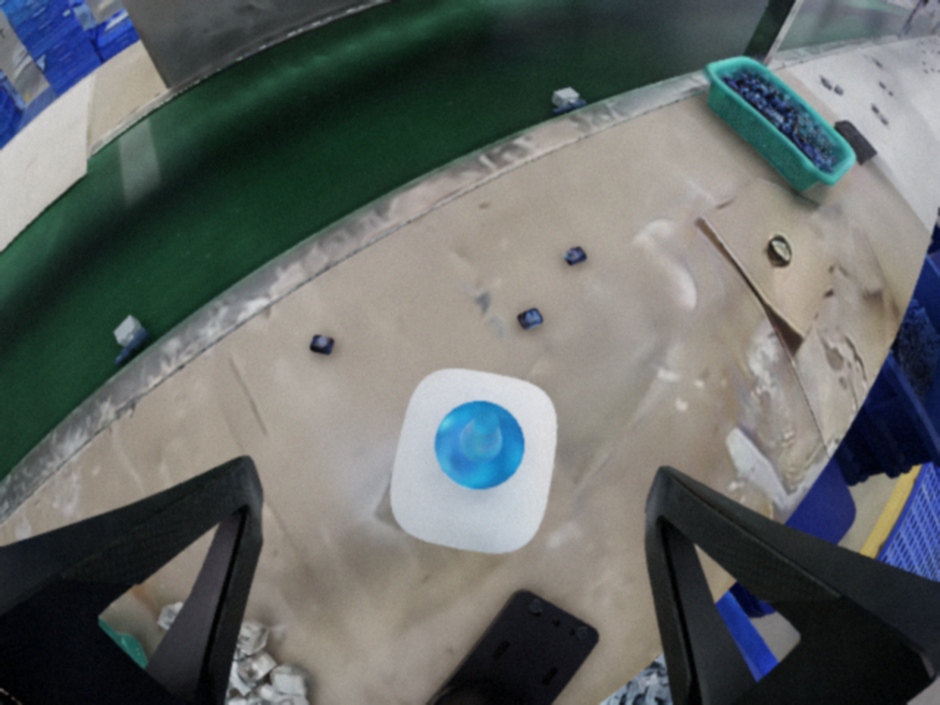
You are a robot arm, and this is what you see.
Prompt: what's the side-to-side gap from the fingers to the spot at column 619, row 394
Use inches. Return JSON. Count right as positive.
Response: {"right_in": 4.7}

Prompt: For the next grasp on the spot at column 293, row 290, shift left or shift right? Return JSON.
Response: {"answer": "left"}

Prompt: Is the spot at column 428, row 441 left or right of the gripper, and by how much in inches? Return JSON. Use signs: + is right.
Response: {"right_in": -0.4}

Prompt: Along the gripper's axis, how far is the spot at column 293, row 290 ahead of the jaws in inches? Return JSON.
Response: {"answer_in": 10.1}

